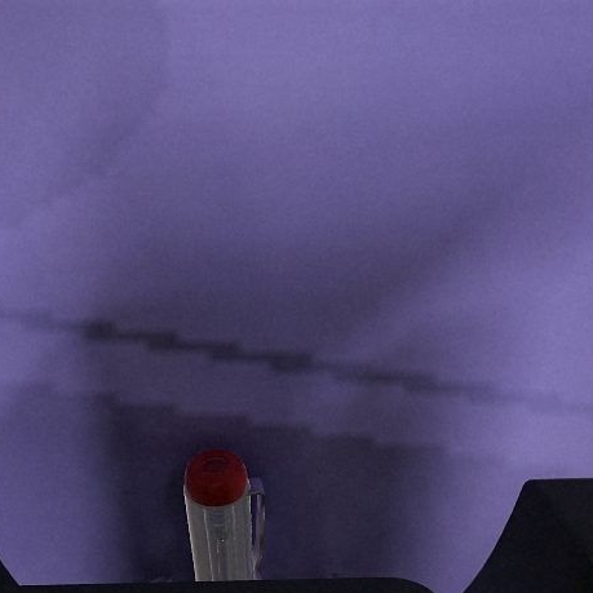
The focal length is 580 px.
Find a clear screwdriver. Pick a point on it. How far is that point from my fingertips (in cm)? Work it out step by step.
Where the fingertips would meet: at (250, 588), depth: about 15.6 cm
Clear screwdriver: at (221, 548), depth: about 13.4 cm
Ahead = object depth - fingertip depth = 13.4 - 15.6 = -2.2 cm
Right of the fingertips: about -0.7 cm
Down from the fingertips: about -1.7 cm
Distance = sqrt(ahead^2 + right^2 + down^2) = sqrt((-2.2)^2 + (-0.7)^2 + (-1.7)^2) = 2.9 cm
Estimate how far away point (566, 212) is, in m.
0.112
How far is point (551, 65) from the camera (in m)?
0.099
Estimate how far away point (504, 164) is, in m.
0.108
